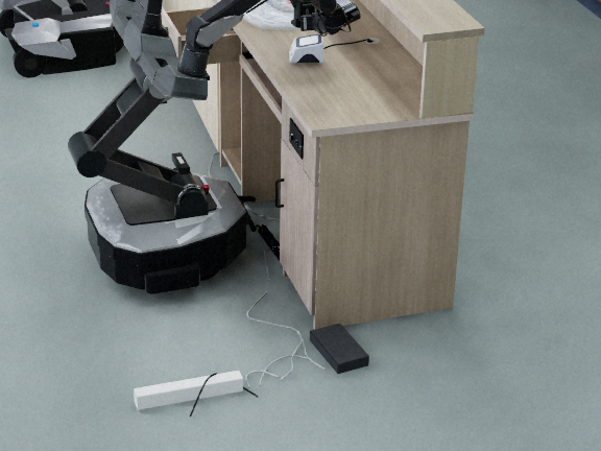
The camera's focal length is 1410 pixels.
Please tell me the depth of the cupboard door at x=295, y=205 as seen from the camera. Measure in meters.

about 4.48m

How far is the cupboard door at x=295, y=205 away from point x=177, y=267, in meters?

about 0.45m

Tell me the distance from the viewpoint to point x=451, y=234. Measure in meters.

about 4.49m

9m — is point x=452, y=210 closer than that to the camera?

yes

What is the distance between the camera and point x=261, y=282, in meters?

about 4.76m

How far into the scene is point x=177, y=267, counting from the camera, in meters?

about 4.60m

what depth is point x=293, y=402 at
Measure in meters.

about 4.19m

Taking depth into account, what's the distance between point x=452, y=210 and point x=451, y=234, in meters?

about 0.09m

